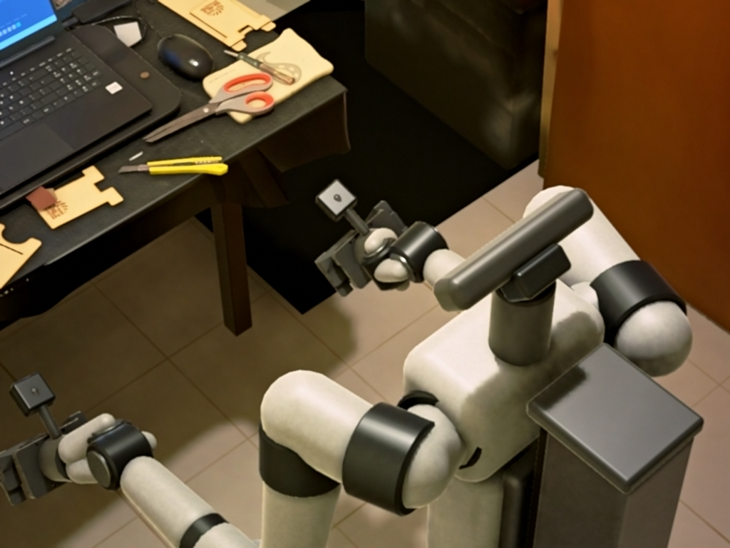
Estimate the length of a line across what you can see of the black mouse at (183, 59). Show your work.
Real size ≈ 5.8 cm
Endpoints: (174, 72), (196, 42)
Size in pixels = sqrt((196 - 174)^2 + (72 - 42)^2) = 37 px
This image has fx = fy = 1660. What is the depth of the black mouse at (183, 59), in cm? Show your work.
Distance = focal length * real size / size in pixels = 1660 * 5.8 / 37 = 260.2 cm
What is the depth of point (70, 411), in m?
3.06
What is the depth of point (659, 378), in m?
3.10
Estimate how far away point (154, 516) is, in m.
1.88
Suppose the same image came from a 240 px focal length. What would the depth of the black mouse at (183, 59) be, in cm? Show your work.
Distance = focal length * real size / size in pixels = 240 * 5.8 / 37 = 37.6 cm
